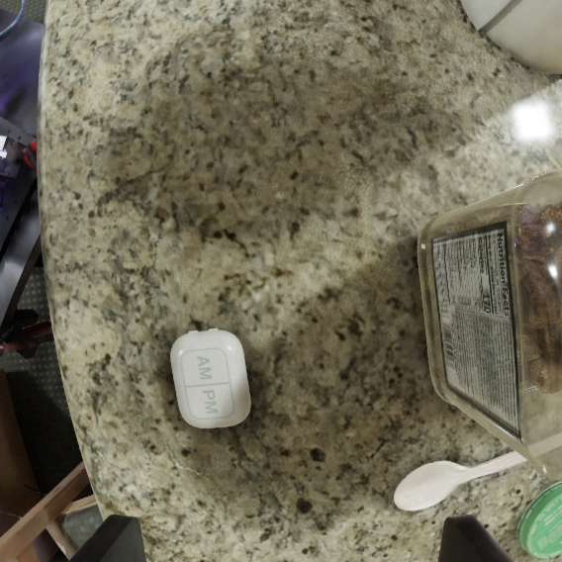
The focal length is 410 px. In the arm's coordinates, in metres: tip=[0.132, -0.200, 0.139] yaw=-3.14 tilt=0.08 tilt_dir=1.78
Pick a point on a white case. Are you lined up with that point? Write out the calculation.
White case: at (213, 366)
Where the gripper would land: (286, 378)
Error right in the picture ≈ -0.042 m
Error up in the picture ≈ 0.012 m
Picture right, in the arm's axes = (cos(yaw), sin(yaw)) = (cos(-3.14), sin(-3.14)) = (-1.000, -0.002)
Picture up, in the arm's axes = (-sin(yaw), cos(yaw)) = (0.002, -1.000)
Move = error right × picture right + error up × picture up = -0.042 × (-1.000, -0.002) + 0.012 × (0.002, -1.000) = (0.042, -0.012) m
Goal = tip + move = (0.132, -0.200) + (0.042, -0.012) = (0.174, -0.212) m
Length of the move = √(0.042² + (-0.012)²) = 0.044 m
Lined up (within 0.02 m)? 0.044 ≥ 0.02, so no
